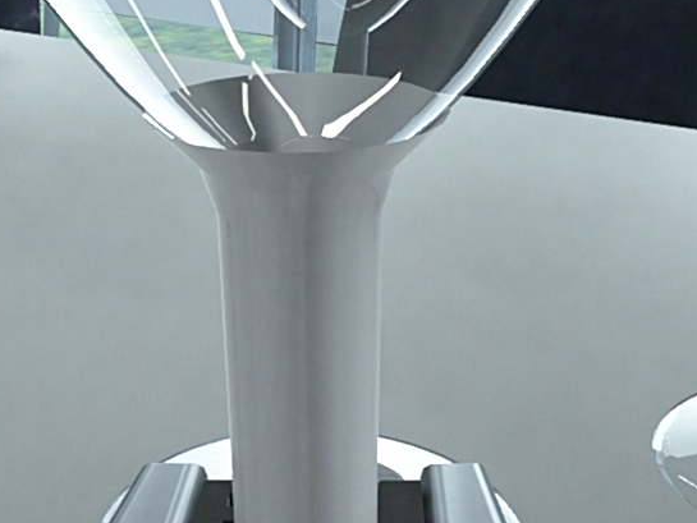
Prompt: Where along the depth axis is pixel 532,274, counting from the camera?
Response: Around 325 millimetres

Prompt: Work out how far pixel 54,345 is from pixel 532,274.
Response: Around 115 millimetres

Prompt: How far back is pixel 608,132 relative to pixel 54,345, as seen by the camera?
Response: Around 174 millimetres

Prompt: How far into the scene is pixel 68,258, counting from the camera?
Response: Around 321 millimetres

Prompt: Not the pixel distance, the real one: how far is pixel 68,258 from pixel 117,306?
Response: Around 31 millimetres

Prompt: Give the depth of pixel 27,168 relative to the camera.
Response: Around 386 millimetres

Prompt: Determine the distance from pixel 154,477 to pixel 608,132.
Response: Around 377 millimetres

